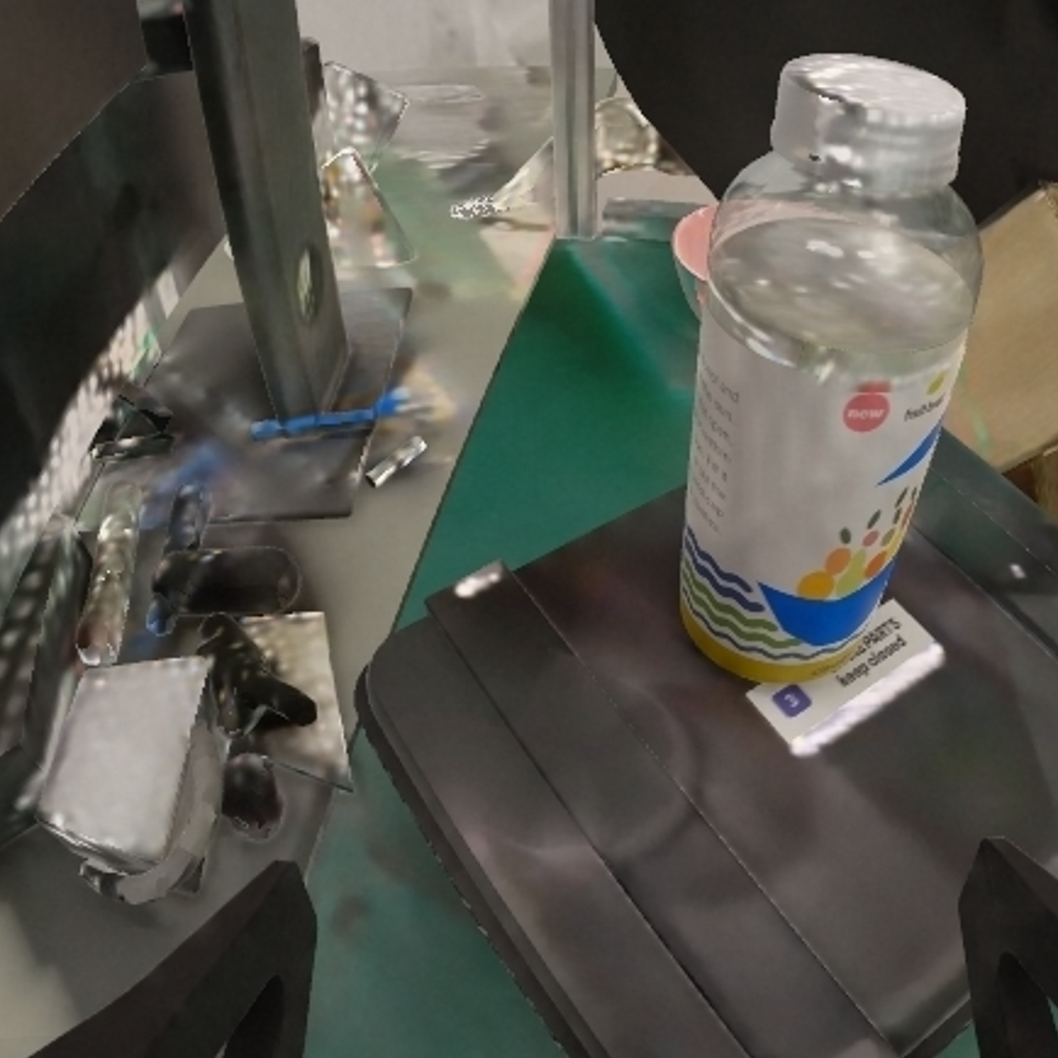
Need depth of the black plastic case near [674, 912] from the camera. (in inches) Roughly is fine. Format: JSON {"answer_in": 9}
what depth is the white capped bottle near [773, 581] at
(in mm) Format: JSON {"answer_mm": 238}
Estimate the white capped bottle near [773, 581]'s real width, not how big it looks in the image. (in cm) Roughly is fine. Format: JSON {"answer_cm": 6}
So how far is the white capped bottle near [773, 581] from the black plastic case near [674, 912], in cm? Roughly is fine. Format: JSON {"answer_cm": 9}
